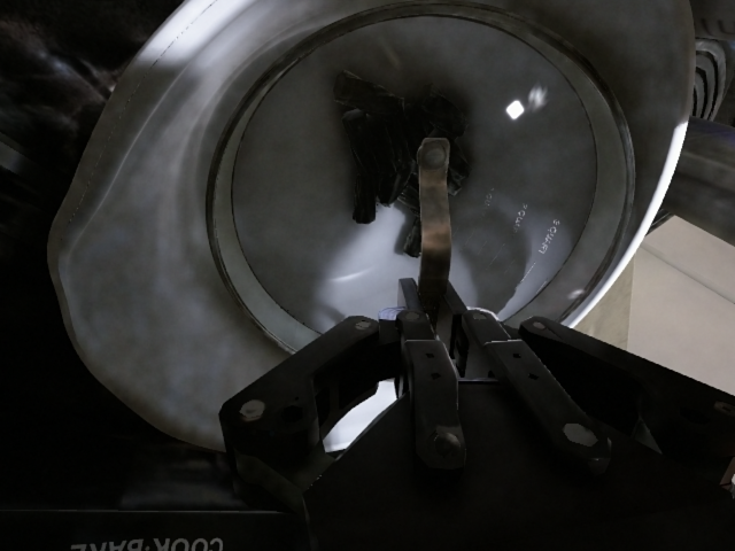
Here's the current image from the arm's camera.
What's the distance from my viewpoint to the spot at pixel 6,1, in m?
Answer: ~0.143m
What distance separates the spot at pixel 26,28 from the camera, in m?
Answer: ~0.150m
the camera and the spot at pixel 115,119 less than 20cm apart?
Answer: Yes
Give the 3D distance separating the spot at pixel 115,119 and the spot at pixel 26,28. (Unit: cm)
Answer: ~14.0cm
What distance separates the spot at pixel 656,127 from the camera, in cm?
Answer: ~15.5cm
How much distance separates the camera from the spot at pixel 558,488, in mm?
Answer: ~64mm
